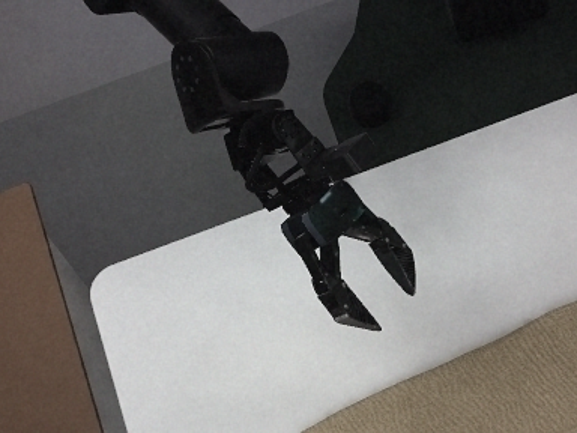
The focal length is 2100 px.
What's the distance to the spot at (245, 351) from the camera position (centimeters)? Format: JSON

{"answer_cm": 260}

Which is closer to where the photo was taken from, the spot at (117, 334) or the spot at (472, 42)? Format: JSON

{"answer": "spot at (117, 334)"}

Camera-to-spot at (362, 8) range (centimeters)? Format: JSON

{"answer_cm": 329}

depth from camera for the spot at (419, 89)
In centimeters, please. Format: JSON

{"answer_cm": 321}

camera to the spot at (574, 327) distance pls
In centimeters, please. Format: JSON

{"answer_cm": 251}

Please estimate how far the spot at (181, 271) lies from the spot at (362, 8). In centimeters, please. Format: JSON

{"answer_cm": 79}

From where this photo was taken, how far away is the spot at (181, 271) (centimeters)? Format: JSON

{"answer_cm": 266}

